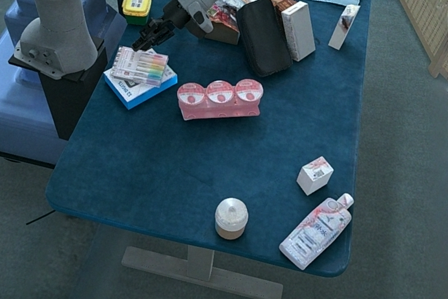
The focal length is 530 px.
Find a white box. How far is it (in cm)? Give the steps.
Position in the image: (297, 14)
Endpoints: (293, 4), (304, 57)
Size in the image = √((304 - 293)² + (57 - 4)²) = 54 px
Real size ≈ 15.6 cm
Depth = focal length × real size / size in the image = 530 × 15.6 / 54 = 153.1 cm
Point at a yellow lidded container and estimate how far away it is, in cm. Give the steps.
Position in the image: (141, 7)
Endpoints: (122, 6), (149, 9)
Size in the image = √((149 - 122)² + (9 - 6)²) = 27 px
Real size ≈ 8.1 cm
Depth = focal length × real size / size in the image = 530 × 8.1 / 27 = 159.0 cm
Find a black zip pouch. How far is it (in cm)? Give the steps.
Position in the image: (266, 57)
Endpoints: (250, 2), (275, 72)
Size in the image = √((275 - 250)² + (72 - 2)²) = 74 px
Real size ≈ 20.6 cm
Depth = focal length × real size / size in the image = 530 × 20.6 / 74 = 147.5 cm
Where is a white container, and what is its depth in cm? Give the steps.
Position in the image: (334, 214)
Endpoints: (289, 259), (342, 205)
Size in the image = √((342 - 289)² + (259 - 205)²) = 76 px
Real size ≈ 18.0 cm
Depth = focal length × real size / size in the image = 530 × 18.0 / 76 = 125.5 cm
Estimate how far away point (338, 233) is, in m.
1.181
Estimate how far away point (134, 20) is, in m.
1.539
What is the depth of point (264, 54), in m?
1.441
